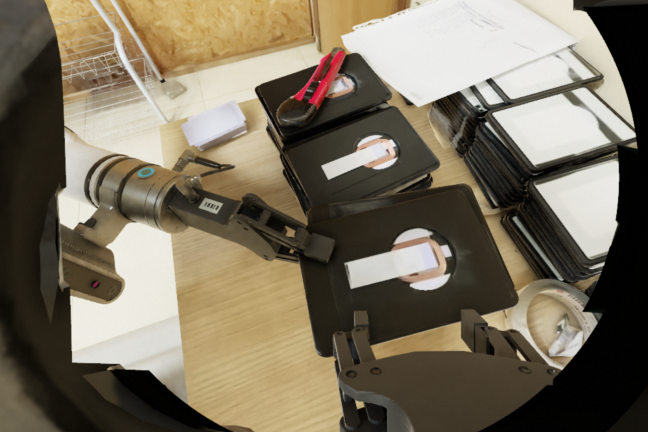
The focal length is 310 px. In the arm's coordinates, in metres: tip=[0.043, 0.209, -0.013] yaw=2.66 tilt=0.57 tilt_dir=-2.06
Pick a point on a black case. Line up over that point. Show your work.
Black case: at (463, 281)
Where the gripper would land: (407, 331)
Error right in the image ≈ 0.046 m
Error up in the image ≈ 0.033 m
Image right, in the arm's axes = (cos(yaw), sin(yaw)) = (cos(2.66), sin(2.66)) = (-0.886, 0.463)
Image up, in the arm's axes = (-sin(yaw), cos(yaw)) = (-0.463, -0.886)
Move = error right × image right + error up × image up = 0.046 × (-0.886, 0.463) + 0.033 × (-0.463, -0.886) = (-0.056, -0.008) m
Target = tip + move = (0.043, 0.209) + (-0.056, -0.008) = (-0.013, 0.201) m
Length of the move = √((-0.056)² + (-0.008)²) = 0.057 m
Lined up before the move (within 0.02 m)? 0.057 ≥ 0.02, so no
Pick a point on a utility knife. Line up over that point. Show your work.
Utility knife: at (295, 111)
Where the gripper would land: (407, 331)
Error right in the image ≈ -0.098 m
Error up in the image ≈ 0.246 m
Image right, in the arm's axes = (cos(yaw), sin(yaw)) = (cos(2.66), sin(2.66)) = (-0.886, 0.463)
Image up, in the arm's axes = (-sin(yaw), cos(yaw)) = (-0.463, -0.886)
Move = error right × image right + error up × image up = -0.098 × (-0.886, 0.463) + 0.246 × (-0.463, -0.886) = (-0.027, -0.263) m
Target = tip + move = (0.043, 0.209) + (-0.027, -0.263) = (0.016, -0.054) m
Length of the move = √((-0.027)² + (-0.263)²) = 0.264 m
Lined up before the move (within 0.02 m)? 0.264 ≥ 0.02, so no
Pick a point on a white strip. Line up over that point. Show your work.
White strip: at (405, 260)
Where the gripper would land: (407, 331)
Error right in the image ≈ 0.004 m
Error up in the image ≈ 0.051 m
Image right, in the arm's axes = (cos(yaw), sin(yaw)) = (cos(2.66), sin(2.66)) = (-0.886, 0.463)
Image up, in the arm's axes = (-sin(yaw), cos(yaw)) = (-0.463, -0.886)
Move = error right × image right + error up × image up = 0.004 × (-0.886, 0.463) + 0.051 × (-0.463, -0.886) = (-0.027, -0.043) m
Target = tip + move = (0.043, 0.209) + (-0.027, -0.043) = (0.016, 0.166) m
Length of the move = √((-0.027)² + (-0.043)²) = 0.051 m
Lined up before the move (within 0.02 m)? 0.051 ≥ 0.02, so no
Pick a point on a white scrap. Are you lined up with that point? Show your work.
White scrap: at (570, 338)
Where the gripper would land: (407, 331)
Error right in the image ≈ 0.211 m
Error up in the image ≈ 0.009 m, after correcting for the viewing angle (in raw pixels, the point is below the landing spot)
Image right, in the arm's axes = (cos(yaw), sin(yaw)) = (cos(2.66), sin(2.66)) = (-0.886, 0.463)
Image up, in the arm's axes = (-sin(yaw), cos(yaw)) = (-0.463, -0.886)
Move = error right × image right + error up × image up = 0.211 × (-0.886, 0.463) + 0.009 × (-0.463, -0.886) = (-0.191, 0.090) m
Target = tip + move = (0.043, 0.209) + (-0.191, 0.090) = (-0.148, 0.299) m
Length of the move = √((-0.191)² + 0.090²) = 0.211 m
Lined up (within 0.02 m)? 0.211 ≥ 0.02, so no
